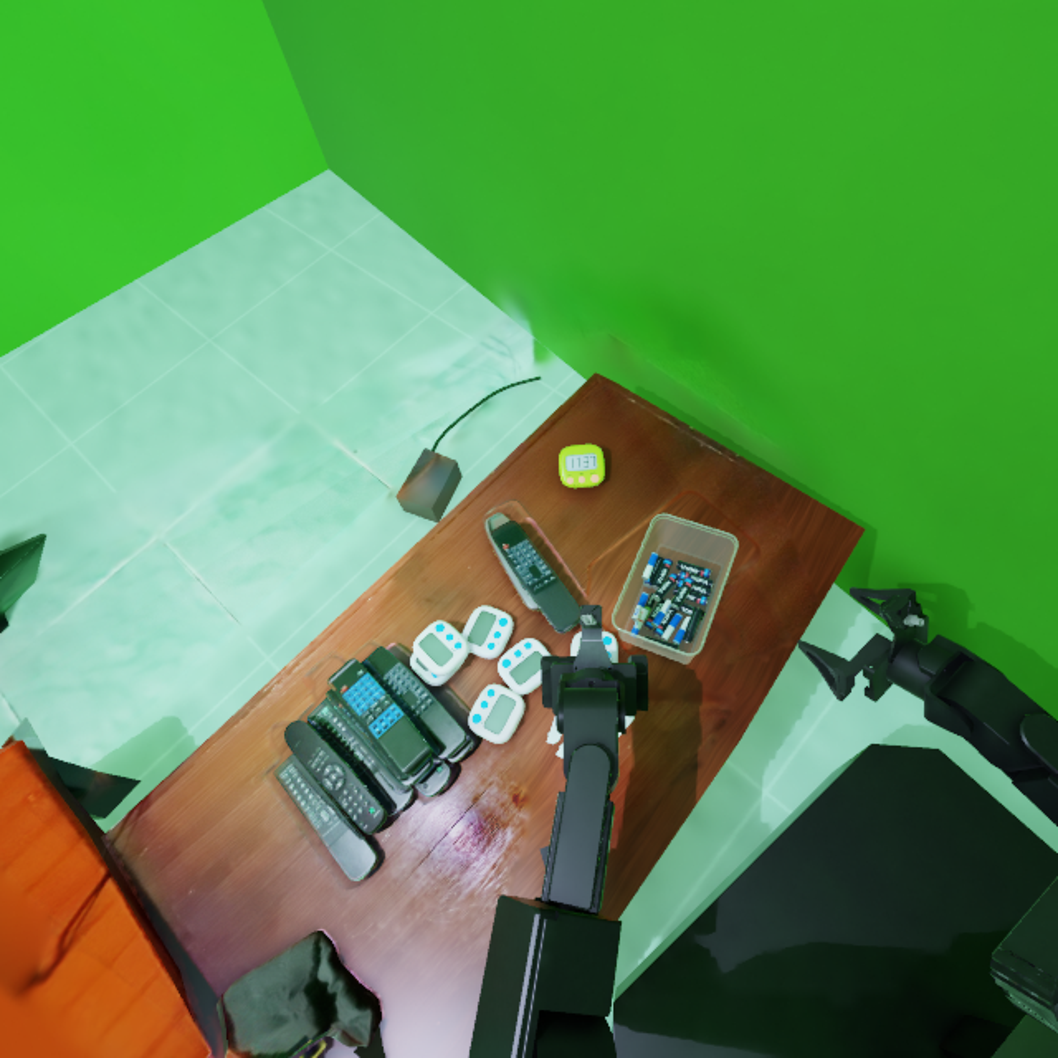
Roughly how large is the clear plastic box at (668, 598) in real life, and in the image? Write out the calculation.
True size ≈ 19.9 cm
Edge pixels: (650, 651), (696, 522)
Size in the image = sqrt((696 - 650)^2 + (651 - 522)^2) = 137 px
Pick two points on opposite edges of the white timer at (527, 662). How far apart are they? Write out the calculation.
True size ≈ 7.3 cm
Edge pixels: (506, 684), (543, 647)
Size in the image = sqrt((543 - 506)^2 + (684 - 647)^2) = 52 px
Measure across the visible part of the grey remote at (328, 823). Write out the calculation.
True size ≈ 19.2 cm
Edge pixels: (281, 764), (368, 872)
Size in the image = sqrt((368 - 281)^2 + (872 - 764)^2) = 139 px
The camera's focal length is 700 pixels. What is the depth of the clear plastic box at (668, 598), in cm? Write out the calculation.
Depth = focal length * true size / size in the image = 700 * 19.9 / 137 = 101.7 cm
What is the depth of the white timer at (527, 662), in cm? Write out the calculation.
Depth = focal length * true size / size in the image = 700 * 7.3 / 52 = 98.3 cm
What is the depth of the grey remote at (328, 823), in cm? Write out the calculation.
Depth = focal length * true size / size in the image = 700 * 19.2 / 139 = 96.7 cm
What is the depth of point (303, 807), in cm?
93.4
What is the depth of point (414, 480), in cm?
150.6
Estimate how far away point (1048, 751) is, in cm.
68.6
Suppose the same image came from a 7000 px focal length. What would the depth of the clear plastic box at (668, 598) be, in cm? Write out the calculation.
Depth = focal length * true size / size in the image = 7000 * 19.9 / 137 = 1016.8 cm
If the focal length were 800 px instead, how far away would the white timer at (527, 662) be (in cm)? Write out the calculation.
Depth = focal length * true size / size in the image = 800 * 7.3 / 52 = 112.3 cm
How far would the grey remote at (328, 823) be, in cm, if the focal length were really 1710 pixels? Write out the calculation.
Depth = focal length * true size / size in the image = 1710 * 19.2 / 139 = 236.2 cm
